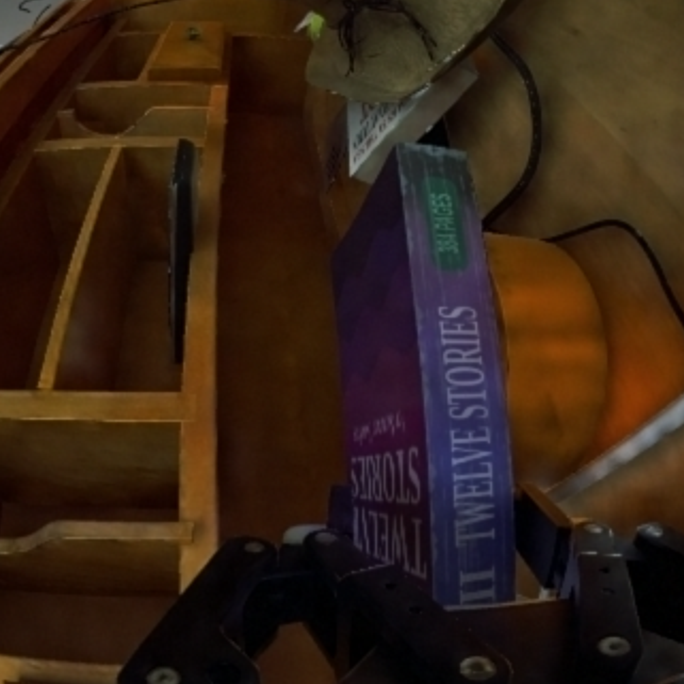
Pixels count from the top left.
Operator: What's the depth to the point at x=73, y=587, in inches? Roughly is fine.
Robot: 10 inches
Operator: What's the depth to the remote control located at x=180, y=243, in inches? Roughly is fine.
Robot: 12 inches
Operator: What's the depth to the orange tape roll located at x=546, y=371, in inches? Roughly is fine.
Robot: 6 inches
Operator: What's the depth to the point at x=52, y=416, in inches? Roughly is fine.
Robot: 9 inches
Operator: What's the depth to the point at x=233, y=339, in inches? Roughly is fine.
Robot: 18 inches
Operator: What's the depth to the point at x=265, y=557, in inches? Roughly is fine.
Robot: 4 inches
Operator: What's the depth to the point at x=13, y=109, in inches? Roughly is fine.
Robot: 14 inches
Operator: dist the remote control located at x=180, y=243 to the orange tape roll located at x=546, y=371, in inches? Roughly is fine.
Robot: 9 inches
